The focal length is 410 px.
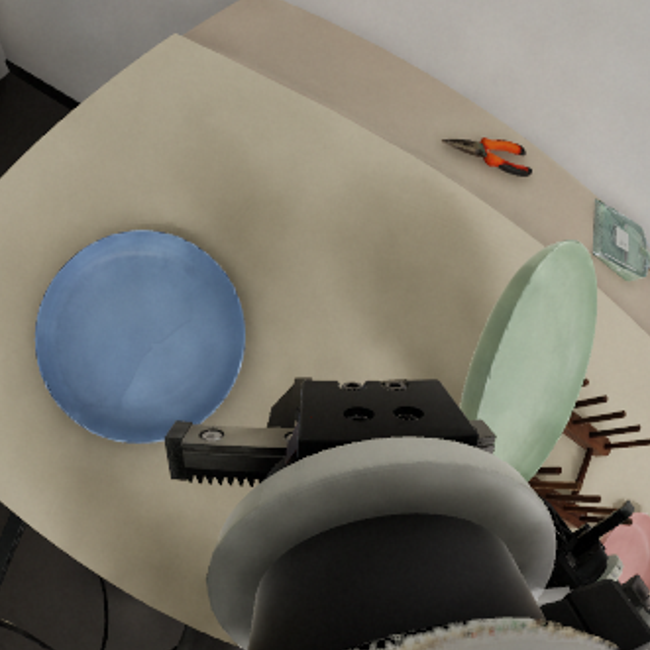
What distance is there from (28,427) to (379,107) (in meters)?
0.57

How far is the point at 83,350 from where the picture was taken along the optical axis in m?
0.33

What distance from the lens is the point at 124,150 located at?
0.39m

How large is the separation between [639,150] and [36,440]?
2.897 feet

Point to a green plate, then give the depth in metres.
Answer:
(519, 366), 0.268 metres

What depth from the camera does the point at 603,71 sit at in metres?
0.42

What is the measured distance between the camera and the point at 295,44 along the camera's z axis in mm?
505

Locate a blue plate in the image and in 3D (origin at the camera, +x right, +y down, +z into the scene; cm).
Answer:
(138, 311), at (-17.1, -1.0, 35.3)

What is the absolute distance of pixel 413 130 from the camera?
1.682ft

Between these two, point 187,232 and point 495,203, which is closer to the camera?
point 187,232

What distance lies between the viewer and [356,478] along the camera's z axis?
0.192 ft

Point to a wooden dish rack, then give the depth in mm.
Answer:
(566,511), 403 mm

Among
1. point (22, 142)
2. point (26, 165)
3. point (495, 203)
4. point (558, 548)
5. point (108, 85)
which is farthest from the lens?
point (22, 142)

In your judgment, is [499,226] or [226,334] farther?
[499,226]

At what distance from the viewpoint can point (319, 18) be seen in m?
0.54

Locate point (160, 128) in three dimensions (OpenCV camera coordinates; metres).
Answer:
(-0.191, -0.223, 0.411)

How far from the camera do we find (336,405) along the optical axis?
8.7 centimetres

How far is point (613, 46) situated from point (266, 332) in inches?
23.56

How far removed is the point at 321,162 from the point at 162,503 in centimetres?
39.8

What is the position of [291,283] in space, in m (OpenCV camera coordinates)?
(-0.033, -0.041, 0.406)

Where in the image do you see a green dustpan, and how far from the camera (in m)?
[627, 262], 0.543 m
